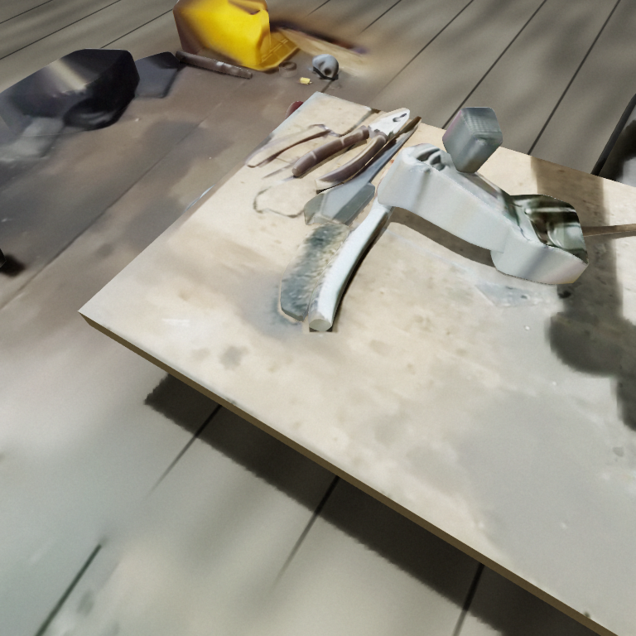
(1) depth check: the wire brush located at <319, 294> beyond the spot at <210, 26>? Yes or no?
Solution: no
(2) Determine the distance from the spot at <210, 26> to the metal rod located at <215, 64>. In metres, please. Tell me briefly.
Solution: Close to 0.083 m.
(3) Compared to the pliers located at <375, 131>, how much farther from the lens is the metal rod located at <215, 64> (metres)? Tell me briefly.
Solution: 0.562 m behind.
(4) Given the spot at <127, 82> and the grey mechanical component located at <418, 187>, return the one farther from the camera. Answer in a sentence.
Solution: The spot at <127, 82> is more distant.
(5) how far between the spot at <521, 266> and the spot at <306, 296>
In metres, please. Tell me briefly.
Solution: 0.208 m
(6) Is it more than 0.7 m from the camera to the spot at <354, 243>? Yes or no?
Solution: no
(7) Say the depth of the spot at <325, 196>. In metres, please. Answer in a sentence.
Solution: The camera is 0.485 m from the spot at <325, 196>.
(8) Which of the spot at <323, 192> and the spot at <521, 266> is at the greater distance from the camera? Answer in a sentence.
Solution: The more distant is the spot at <323, 192>.
